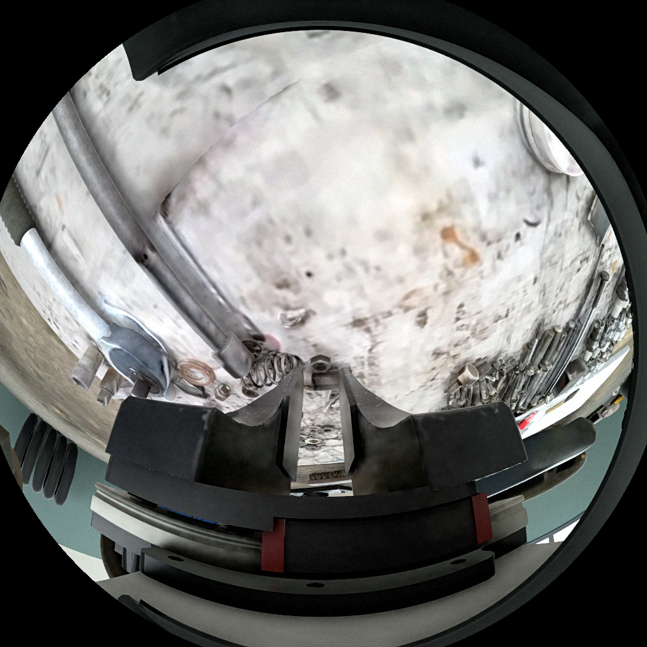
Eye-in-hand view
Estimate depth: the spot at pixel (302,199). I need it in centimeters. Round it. 9 centimeters
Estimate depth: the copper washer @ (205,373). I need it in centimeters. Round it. 16 centimeters
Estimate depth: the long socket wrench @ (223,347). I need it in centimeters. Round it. 12 centimeters
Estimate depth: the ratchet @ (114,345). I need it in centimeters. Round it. 12 centimeters
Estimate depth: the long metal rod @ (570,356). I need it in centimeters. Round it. 16 centimeters
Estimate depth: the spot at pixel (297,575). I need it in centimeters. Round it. 2 centimeters
